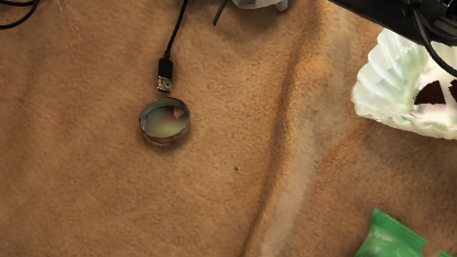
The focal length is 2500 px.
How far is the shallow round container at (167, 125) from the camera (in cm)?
226.0
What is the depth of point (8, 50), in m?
2.26
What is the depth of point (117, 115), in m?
2.20
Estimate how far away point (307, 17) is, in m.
2.23
